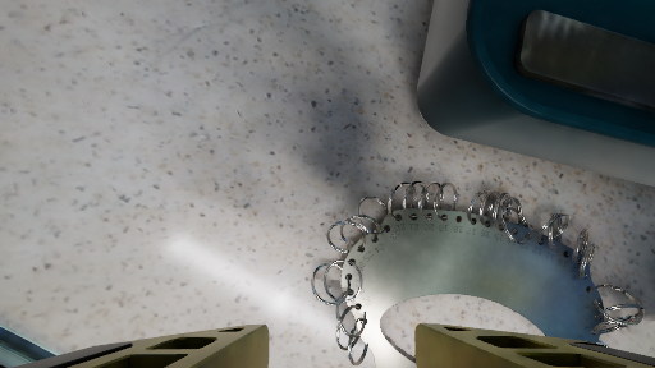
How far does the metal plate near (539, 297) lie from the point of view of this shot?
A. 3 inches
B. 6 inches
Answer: B.
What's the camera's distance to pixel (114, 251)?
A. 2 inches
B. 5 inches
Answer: B.
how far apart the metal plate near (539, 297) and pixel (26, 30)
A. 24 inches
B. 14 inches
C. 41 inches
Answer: B.
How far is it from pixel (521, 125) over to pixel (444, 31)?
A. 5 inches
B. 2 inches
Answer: B.
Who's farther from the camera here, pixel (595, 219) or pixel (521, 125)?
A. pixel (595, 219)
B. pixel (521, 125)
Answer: A.
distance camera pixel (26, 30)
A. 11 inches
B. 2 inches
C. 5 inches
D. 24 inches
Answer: C.
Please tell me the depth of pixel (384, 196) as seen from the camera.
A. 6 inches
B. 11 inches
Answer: A.
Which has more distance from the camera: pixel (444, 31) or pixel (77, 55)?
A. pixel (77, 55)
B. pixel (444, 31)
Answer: A.
